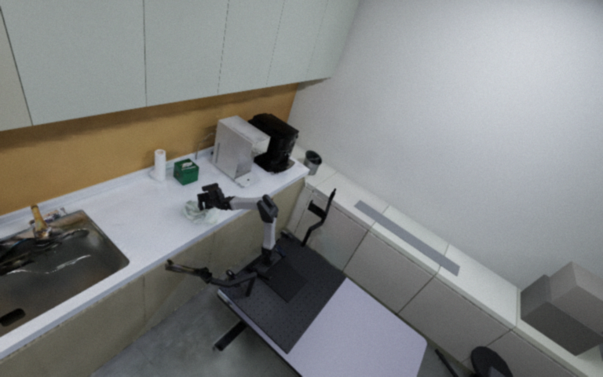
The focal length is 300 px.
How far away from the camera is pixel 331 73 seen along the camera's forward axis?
2.56m

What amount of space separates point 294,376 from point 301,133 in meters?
2.13

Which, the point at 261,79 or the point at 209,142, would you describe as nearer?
the point at 261,79

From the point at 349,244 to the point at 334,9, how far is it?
73.35 inches

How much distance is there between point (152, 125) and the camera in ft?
5.86

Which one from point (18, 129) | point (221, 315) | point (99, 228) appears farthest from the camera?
point (221, 315)

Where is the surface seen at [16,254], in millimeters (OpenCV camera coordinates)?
(-1303, 300, 1354)

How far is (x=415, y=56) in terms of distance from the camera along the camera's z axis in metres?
2.21

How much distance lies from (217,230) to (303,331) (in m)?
0.81

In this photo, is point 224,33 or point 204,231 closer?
point 224,33

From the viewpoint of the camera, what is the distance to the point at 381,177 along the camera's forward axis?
2.72 metres

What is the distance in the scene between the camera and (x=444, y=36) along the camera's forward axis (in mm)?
2069

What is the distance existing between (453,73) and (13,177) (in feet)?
8.65

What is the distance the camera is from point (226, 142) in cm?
204.3

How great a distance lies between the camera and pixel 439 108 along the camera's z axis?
225.3cm

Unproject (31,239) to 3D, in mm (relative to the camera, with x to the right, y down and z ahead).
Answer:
(-1254, 235, 1371)

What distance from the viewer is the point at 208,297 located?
2329mm
